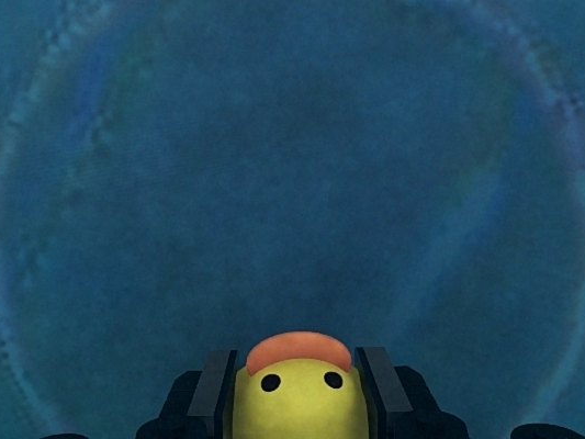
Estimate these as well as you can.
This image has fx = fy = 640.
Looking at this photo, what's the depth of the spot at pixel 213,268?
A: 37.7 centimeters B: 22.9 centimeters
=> B
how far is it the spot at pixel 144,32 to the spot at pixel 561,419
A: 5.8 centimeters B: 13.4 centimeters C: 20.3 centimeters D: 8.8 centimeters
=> C
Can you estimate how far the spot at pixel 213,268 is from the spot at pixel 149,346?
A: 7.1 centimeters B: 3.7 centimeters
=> B
